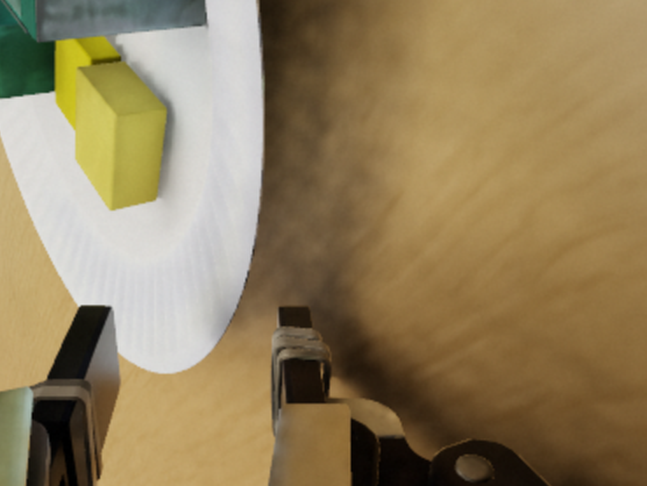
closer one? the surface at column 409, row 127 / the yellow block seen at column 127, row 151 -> the surface at column 409, row 127
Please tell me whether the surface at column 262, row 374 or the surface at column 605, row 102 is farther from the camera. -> the surface at column 262, row 374
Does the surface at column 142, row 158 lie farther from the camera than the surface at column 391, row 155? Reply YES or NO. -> YES
